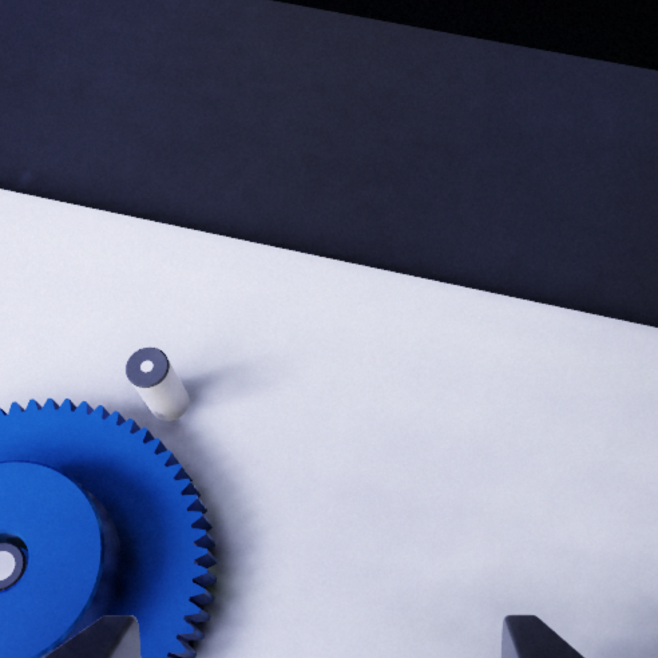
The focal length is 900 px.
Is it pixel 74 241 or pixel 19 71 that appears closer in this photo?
pixel 74 241

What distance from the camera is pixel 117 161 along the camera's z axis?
210 mm

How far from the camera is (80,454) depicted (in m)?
0.163

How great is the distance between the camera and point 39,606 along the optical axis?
0.467 feet

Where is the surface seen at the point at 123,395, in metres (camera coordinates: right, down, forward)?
(-0.040, 0.013, 0.178)

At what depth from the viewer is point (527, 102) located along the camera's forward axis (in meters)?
0.211

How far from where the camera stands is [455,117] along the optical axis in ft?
0.690

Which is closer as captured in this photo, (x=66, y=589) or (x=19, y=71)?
(x=66, y=589)

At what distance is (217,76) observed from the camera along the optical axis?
219 millimetres

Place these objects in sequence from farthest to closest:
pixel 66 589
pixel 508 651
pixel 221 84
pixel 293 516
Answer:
pixel 221 84, pixel 293 516, pixel 66 589, pixel 508 651

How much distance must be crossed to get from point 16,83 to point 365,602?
14.9cm

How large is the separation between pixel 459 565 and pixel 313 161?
97 mm

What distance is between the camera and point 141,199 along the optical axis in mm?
205

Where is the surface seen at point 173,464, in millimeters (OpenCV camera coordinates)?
(-28, 25, 166)

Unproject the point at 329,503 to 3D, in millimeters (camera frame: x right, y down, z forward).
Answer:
(0, 32, 167)

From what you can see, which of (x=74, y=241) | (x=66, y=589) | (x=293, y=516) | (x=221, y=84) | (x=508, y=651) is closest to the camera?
(x=508, y=651)

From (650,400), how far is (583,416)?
0.014 metres

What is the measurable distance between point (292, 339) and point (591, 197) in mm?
76

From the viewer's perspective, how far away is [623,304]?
18.8cm

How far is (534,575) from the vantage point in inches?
6.29

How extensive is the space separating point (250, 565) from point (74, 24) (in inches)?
5.68

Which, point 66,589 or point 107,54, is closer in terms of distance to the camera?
point 66,589
